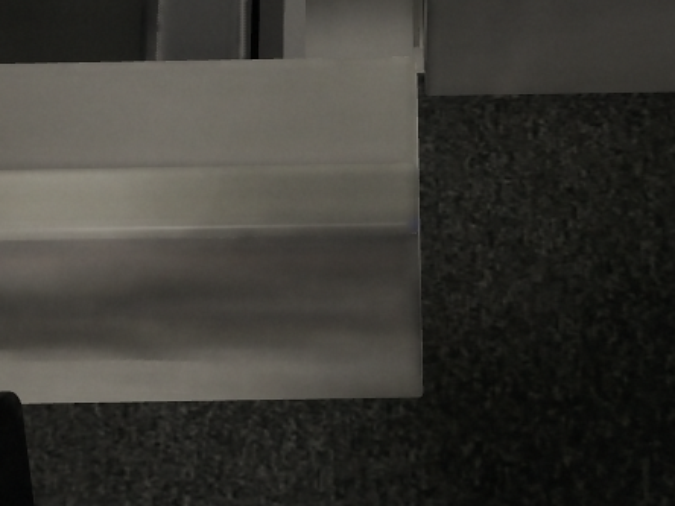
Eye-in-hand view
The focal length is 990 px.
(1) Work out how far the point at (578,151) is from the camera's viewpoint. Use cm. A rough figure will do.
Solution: approximately 93 centimetres
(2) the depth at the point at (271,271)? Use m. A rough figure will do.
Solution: approximately 0.09 metres
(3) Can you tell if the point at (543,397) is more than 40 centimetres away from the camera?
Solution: yep
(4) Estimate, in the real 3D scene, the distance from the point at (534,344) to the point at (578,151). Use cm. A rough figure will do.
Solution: approximately 19 centimetres
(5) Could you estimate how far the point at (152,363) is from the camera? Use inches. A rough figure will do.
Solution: approximately 6 inches
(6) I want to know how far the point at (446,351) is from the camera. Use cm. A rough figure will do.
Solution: approximately 90 centimetres
